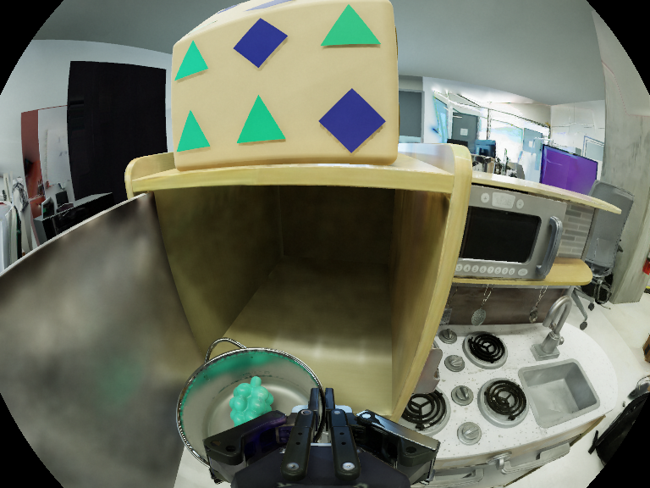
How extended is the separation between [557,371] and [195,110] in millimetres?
896

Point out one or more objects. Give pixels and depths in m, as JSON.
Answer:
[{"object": "tap spout", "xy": [555, 306], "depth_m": 0.373}]

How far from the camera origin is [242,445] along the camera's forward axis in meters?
0.095

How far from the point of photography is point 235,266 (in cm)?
38.5

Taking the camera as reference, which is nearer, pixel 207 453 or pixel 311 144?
pixel 207 453

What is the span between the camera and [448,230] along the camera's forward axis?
14.0cm

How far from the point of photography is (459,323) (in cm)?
60.5

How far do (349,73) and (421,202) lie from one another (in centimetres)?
14.4

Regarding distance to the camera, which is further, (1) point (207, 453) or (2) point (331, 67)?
(2) point (331, 67)

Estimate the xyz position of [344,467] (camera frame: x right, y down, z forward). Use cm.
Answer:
(0.9, 10.0, 7.8)

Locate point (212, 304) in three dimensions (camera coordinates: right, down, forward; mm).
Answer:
(-162, 87, 321)

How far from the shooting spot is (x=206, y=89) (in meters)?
0.141

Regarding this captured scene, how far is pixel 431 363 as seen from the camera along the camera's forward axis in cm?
20.6

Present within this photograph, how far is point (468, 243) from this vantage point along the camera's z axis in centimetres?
37.1

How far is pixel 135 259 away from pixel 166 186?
0.065m

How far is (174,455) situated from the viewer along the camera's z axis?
5.86 inches

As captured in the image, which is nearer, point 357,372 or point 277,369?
point 277,369

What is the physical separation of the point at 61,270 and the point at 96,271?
31 mm
